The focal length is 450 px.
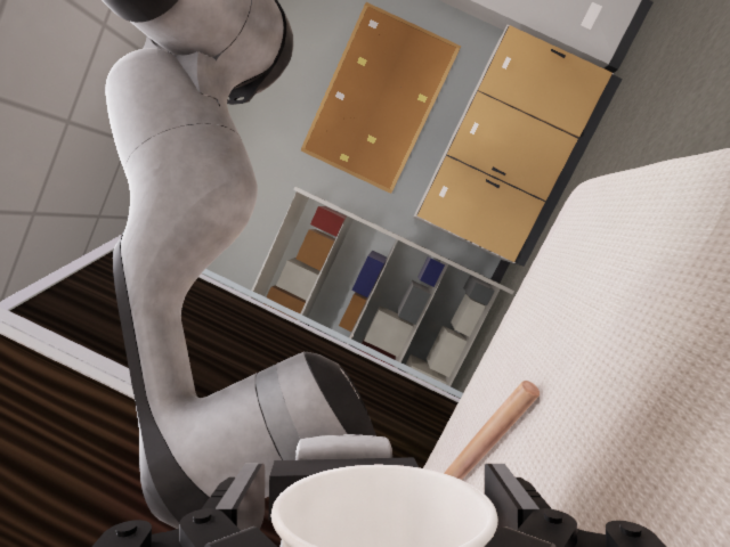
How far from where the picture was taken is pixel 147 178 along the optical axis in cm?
37.1

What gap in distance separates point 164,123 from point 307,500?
329mm

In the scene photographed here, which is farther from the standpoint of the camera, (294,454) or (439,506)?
(294,454)

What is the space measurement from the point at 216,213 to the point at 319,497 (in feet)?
0.893

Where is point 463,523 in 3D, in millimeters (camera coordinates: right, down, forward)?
(36, 92, 163)

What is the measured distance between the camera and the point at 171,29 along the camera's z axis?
0.374 meters

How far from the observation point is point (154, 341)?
0.364 m

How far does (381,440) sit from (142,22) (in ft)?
1.232

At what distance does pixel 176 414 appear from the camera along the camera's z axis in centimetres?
35.1

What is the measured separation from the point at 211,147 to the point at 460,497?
0.331 meters

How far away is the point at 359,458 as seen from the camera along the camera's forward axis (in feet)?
0.948

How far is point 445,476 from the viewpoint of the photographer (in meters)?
0.174

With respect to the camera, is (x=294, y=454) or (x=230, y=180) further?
(x=230, y=180)

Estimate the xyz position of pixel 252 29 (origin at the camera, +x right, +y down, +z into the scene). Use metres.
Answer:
(-0.105, -0.228, 0.416)

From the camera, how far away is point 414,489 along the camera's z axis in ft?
0.589

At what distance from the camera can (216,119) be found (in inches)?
15.64
